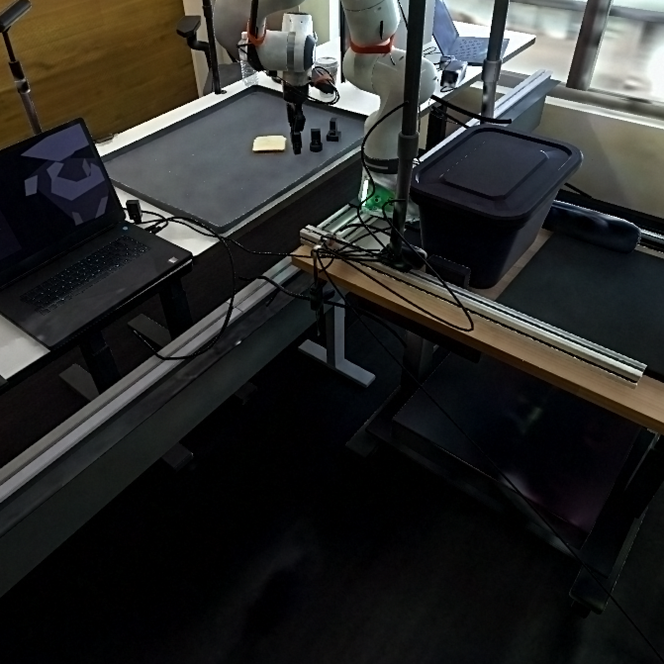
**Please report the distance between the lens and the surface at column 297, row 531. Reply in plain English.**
From the viewpoint of this photo, the surface at column 297, row 531 is 5.6 feet away.

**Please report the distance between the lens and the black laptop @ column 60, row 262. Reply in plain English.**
From the viewpoint of this photo, the black laptop @ column 60, row 262 is 4.6 feet away.

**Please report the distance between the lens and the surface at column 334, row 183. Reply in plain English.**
From the viewpoint of this photo, the surface at column 334, row 183 is 10.4 feet away.

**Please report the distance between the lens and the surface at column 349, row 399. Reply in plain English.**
From the viewpoint of this photo, the surface at column 349, row 399 is 6.8 feet away.

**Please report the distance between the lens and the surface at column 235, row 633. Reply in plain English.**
From the viewpoint of this photo, the surface at column 235, row 633 is 5.0 feet away.

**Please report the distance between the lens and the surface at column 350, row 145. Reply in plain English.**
From the viewpoint of this photo, the surface at column 350, row 145 is 6.0 feet away.

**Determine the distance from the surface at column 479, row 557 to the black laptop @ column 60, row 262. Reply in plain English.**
The straight-line distance between the surface at column 479, row 557 and the black laptop @ column 60, row 262 is 4.5 feet.

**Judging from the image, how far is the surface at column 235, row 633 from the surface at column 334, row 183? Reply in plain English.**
The surface at column 334, row 183 lies at a distance from the surface at column 235, row 633 of about 7.6 feet.

